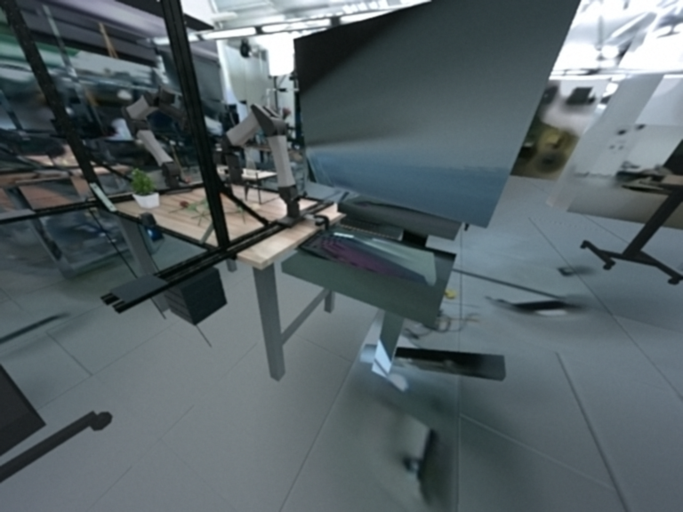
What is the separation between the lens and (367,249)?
0.691m

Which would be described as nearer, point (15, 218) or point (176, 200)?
point (15, 218)

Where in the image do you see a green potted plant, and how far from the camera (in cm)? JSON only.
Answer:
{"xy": [139, 188], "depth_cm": 108.7}

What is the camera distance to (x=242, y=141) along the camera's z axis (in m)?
0.953

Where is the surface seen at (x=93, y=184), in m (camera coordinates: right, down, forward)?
(-1.189, -0.344, 1.041)

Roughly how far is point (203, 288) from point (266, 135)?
2.075ft

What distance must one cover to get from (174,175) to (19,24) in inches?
26.35

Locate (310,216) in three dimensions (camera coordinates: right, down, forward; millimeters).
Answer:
(-154, -199, 1089)

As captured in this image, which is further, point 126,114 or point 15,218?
point 126,114

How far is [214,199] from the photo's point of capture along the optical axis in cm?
70.2

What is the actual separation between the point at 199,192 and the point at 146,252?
1.667ft

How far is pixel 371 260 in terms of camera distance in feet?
2.065

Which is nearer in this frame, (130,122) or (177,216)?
(177,216)

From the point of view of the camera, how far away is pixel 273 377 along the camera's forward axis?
47.41 inches

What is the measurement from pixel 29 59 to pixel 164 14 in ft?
2.798

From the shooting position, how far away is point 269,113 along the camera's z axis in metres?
0.881

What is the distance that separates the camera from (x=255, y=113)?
0.835 m

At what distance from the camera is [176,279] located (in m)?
0.605
